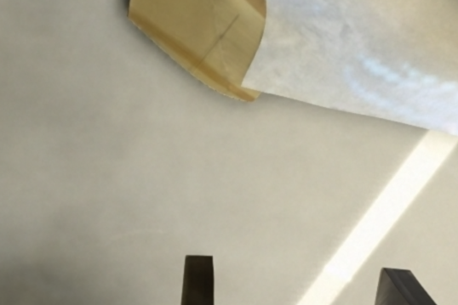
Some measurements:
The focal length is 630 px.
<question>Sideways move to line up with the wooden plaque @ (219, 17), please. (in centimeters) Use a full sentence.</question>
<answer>The lateral shift required before the jaws line up with the wooden plaque @ (219, 17) is 1.8 centimeters left.</answer>
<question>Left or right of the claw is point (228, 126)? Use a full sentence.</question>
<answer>To center on point (228, 126), the arm must translate left.</answer>
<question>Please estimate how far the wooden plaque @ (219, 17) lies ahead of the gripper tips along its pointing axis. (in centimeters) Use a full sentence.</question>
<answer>For the fingertips to be even with the wooden plaque @ (219, 17), the arm must advance 8.8 centimeters.</answer>
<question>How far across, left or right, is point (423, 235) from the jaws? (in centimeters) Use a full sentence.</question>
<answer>To line the gripper up with point (423, 235), it needs to move 7.8 centimeters right.</answer>
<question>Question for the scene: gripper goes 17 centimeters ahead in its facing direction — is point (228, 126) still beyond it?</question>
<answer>nope</answer>
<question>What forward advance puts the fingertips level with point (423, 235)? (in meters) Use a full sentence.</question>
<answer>Depth-wise, along the approach, point (423, 235) lies in front of the fingers by 0.115 meters.</answer>
